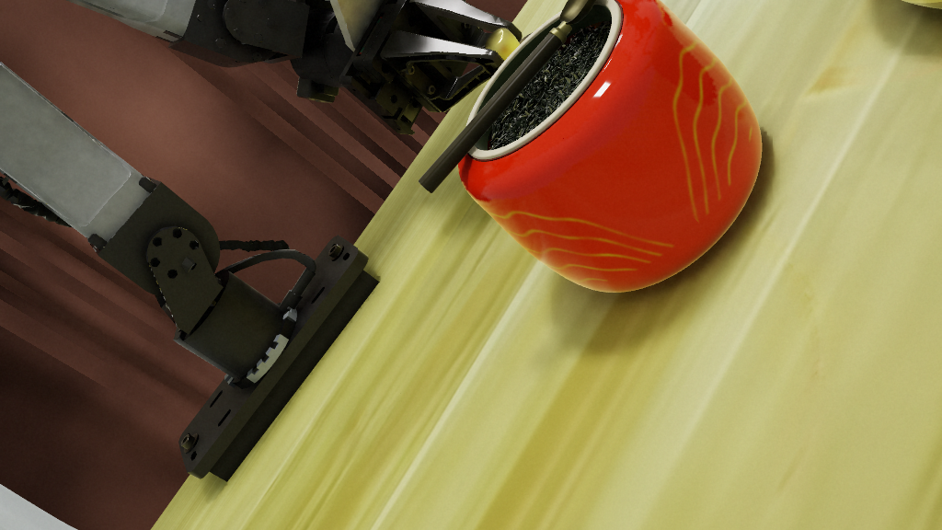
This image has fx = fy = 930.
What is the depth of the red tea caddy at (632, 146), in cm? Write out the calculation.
True size: about 12.0 cm
Endpoints: (540, 261), (711, 50)
Size in pixels = sqrt((711 - 540)^2 + (261 - 50)^2) = 272 px
Depth = focal length * true size / size in pixels = 930 * 12.0 / 272 = 41.0 cm
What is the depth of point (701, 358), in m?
0.39
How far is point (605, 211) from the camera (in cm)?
39.7
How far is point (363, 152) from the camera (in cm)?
181.3
